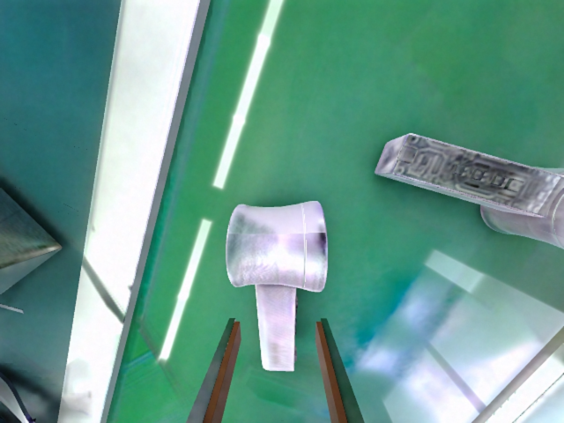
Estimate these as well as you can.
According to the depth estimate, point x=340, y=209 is 13.9 centimeters from the camera.
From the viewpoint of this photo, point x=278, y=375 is 18.1 centimeters away.
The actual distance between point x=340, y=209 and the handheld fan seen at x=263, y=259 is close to 8.2 centimeters.
